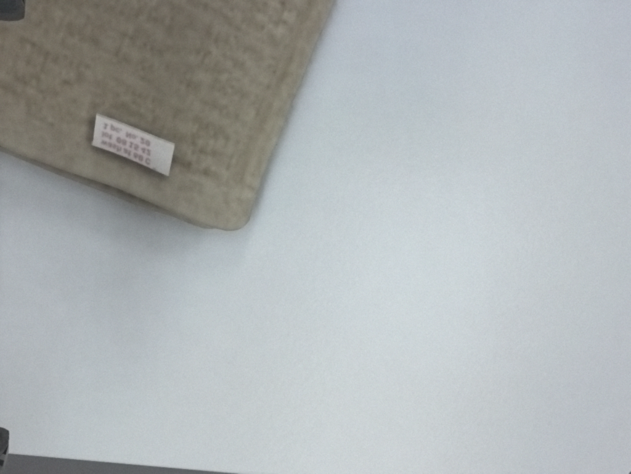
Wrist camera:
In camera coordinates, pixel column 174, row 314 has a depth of 11.4 inches.
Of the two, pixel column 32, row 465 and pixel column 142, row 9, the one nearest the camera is pixel column 142, row 9.
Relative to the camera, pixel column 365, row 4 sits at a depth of 11.8 inches.
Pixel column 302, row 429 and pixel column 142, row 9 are 7.2 inches apart.
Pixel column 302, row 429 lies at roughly 12.7 inches from the camera.
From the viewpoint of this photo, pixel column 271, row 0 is 10.7 inches away.
